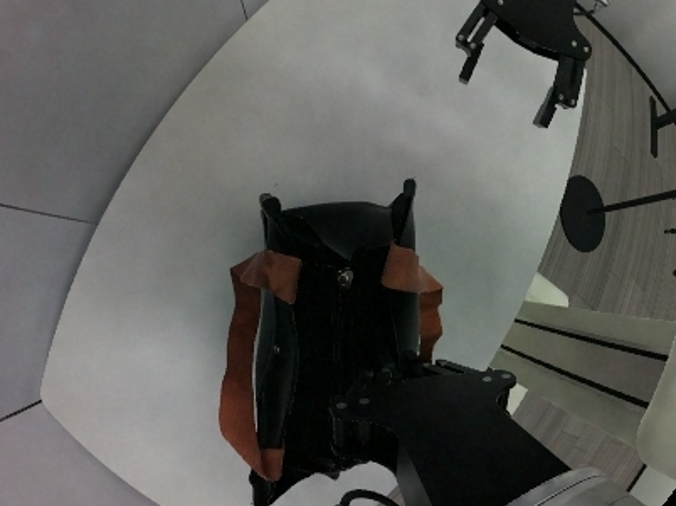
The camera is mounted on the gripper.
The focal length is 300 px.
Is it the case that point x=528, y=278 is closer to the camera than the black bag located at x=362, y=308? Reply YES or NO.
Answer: NO.
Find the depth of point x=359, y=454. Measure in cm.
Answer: 11.1cm.
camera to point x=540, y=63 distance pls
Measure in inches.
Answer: 15.9in.
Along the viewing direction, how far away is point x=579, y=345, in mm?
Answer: 451mm.
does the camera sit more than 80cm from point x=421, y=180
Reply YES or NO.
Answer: NO.
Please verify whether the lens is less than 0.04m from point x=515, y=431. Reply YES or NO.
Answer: NO.
